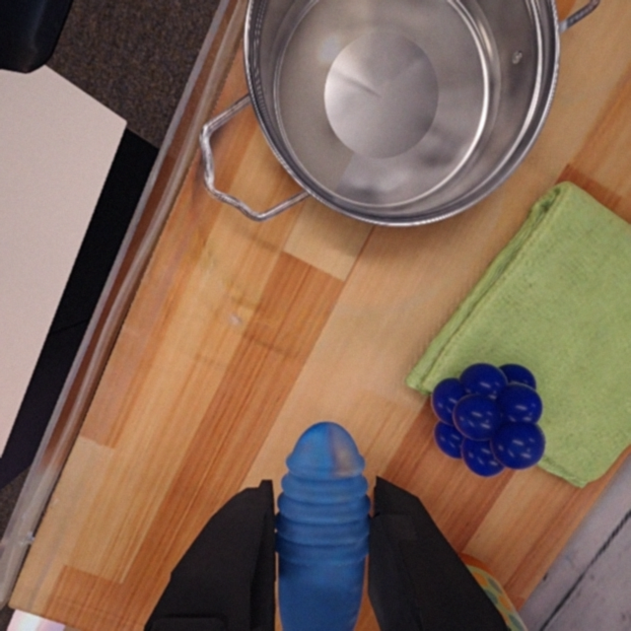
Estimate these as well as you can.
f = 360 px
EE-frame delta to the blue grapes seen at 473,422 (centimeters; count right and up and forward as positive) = 5.5, 1.0, 3.7
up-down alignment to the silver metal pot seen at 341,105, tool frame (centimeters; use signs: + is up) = 12.5
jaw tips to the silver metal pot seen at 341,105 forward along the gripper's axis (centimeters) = 6.8
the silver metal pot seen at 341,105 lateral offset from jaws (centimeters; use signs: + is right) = 0.8
